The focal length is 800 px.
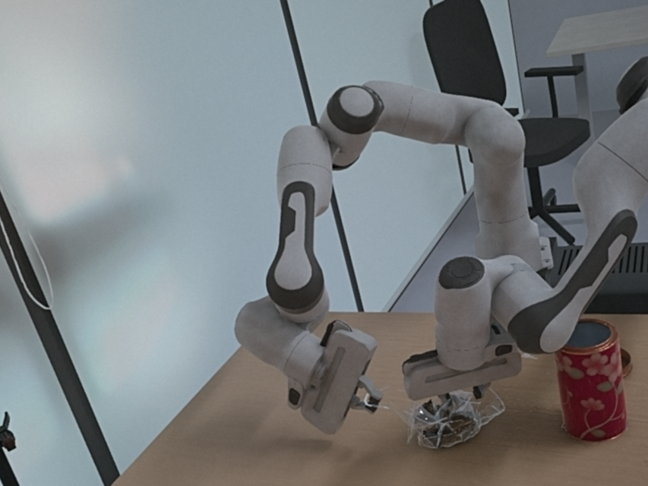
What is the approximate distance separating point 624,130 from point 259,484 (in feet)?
2.737

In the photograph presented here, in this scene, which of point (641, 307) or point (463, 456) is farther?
point (641, 307)

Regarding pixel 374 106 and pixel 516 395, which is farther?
pixel 374 106

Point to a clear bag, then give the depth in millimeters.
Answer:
(480, 410), 1401 millimeters

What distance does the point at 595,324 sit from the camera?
1.297m

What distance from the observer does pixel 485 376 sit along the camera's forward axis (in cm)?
134.1

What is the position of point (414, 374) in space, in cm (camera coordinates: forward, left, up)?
(130.2, -14.8, -21.5)

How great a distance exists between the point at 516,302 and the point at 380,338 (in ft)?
1.875

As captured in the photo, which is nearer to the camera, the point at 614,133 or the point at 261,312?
the point at 614,133

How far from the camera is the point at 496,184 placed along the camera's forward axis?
1702mm

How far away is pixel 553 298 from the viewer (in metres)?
1.174

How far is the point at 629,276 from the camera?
6.234ft

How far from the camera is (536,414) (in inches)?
54.21

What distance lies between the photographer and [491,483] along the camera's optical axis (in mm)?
1252

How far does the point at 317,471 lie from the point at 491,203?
706 millimetres

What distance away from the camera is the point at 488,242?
70.43 inches

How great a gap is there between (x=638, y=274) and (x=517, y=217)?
384 mm

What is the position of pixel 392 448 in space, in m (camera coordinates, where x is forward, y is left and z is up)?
(1.388, -0.119, -0.358)
